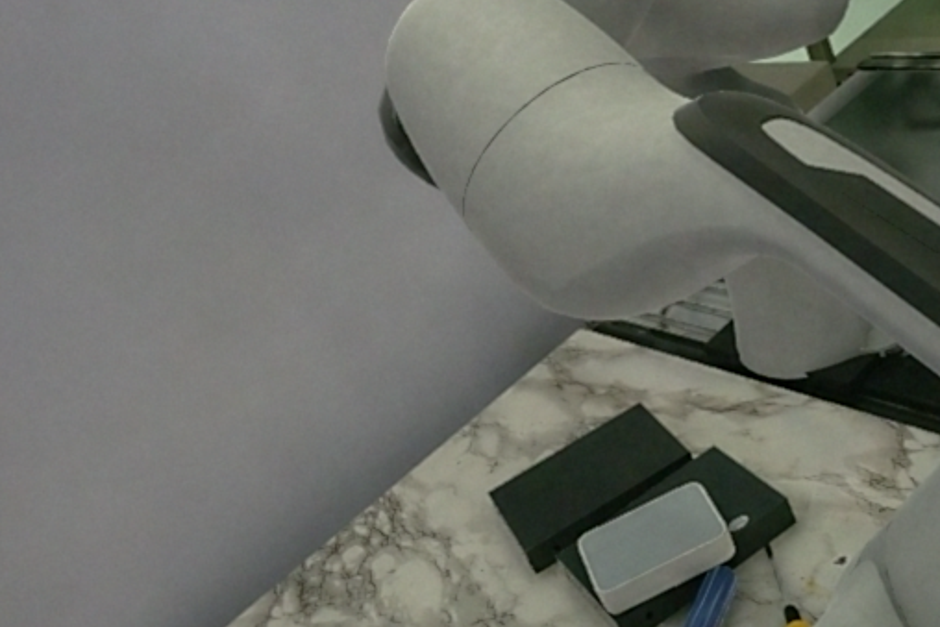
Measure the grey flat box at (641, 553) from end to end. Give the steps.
True size ≈ 10.3 cm
Edges: (592, 578), (719, 515)
Size in the image = √((719 − 592)² + (578 − 515)²) = 142 px
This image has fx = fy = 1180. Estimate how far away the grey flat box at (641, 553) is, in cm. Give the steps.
Depth = focal length × true size / size in the image = 1180 × 10.3 / 142 = 85.6 cm
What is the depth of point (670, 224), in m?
0.452
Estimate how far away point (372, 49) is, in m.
1.143
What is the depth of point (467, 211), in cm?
52.7
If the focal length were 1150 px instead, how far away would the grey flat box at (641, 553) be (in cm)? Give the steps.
Depth = focal length × true size / size in the image = 1150 × 10.3 / 142 = 83.4 cm
